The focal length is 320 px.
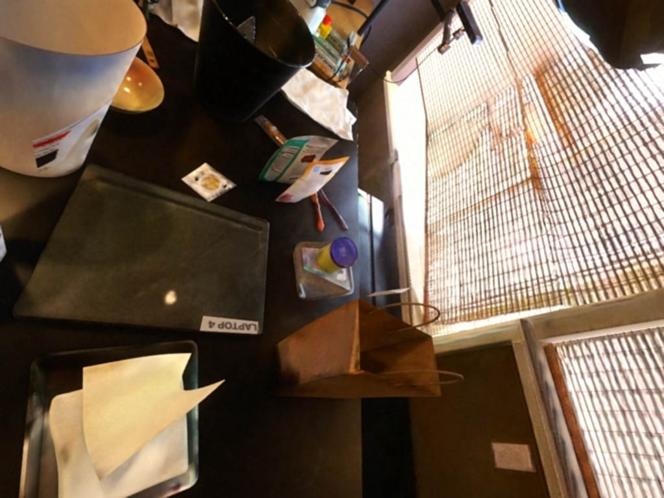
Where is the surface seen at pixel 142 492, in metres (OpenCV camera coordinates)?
(-0.289, 0.372, 0.481)

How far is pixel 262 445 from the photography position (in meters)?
0.624

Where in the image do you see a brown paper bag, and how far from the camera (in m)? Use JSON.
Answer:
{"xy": [397, 354], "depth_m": 0.713}

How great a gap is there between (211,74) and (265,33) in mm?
222

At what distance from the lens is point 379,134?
7.315 feet

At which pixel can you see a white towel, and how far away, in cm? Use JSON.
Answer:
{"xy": [325, 100], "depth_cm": 120.8}

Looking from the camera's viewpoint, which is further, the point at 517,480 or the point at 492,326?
the point at 492,326

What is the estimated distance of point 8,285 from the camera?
0.486m

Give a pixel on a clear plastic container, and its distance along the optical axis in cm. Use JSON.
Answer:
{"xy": [337, 284], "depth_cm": 82.6}

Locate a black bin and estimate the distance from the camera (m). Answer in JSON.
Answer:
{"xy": [220, 61], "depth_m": 0.713}

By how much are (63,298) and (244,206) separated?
1.370 feet

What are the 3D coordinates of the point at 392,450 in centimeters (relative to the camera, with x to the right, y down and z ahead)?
(25.6, 85.1, 133.2)

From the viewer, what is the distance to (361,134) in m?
2.441

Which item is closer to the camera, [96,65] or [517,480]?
[96,65]

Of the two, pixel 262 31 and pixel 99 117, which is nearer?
pixel 99 117

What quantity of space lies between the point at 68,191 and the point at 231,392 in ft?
1.599

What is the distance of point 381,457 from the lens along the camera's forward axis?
136.4 cm

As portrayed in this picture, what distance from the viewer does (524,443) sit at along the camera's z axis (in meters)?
0.972

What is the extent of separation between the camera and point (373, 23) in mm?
2180

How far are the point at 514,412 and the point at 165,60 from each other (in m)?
1.470

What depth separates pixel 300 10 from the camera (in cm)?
123.3

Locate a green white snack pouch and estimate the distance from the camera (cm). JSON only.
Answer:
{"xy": [302, 154], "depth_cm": 83.7}
